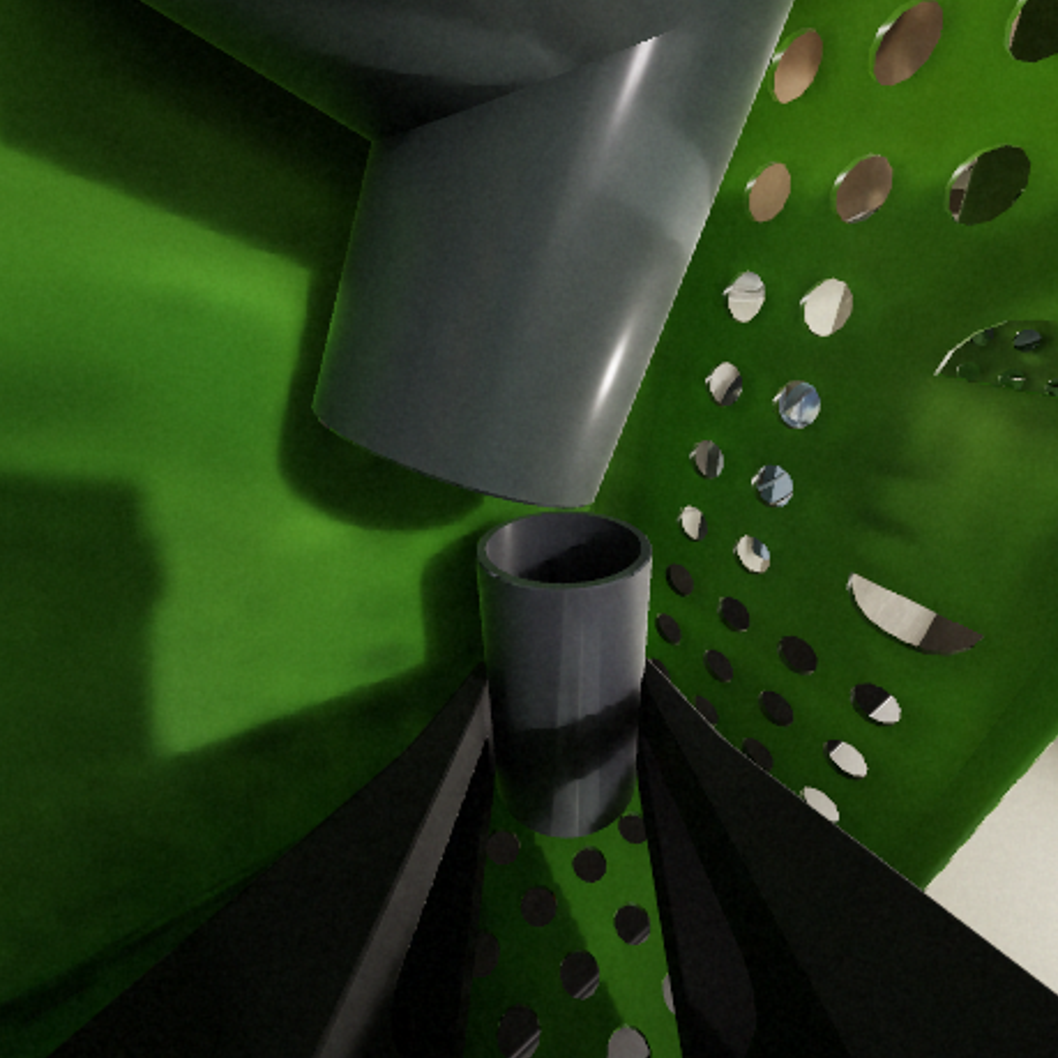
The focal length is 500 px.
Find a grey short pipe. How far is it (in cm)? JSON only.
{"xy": [542, 593], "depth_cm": 7.4}
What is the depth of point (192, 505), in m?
0.069
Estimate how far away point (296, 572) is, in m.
0.083
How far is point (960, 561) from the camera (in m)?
0.071
